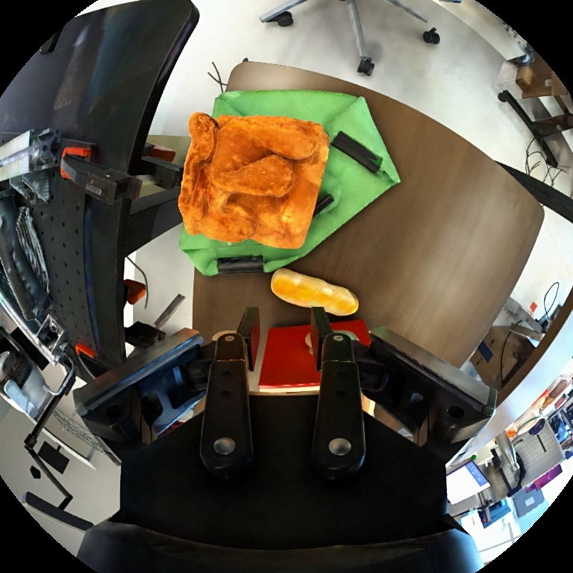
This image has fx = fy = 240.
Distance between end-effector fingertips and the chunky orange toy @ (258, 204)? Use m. 0.096
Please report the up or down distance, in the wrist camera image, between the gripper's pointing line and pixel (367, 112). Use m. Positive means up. +0.161
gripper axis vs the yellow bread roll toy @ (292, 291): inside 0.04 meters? yes
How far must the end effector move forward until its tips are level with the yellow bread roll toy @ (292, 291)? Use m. 0.100
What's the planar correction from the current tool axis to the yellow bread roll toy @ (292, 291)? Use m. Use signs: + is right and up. +0.007, -0.015
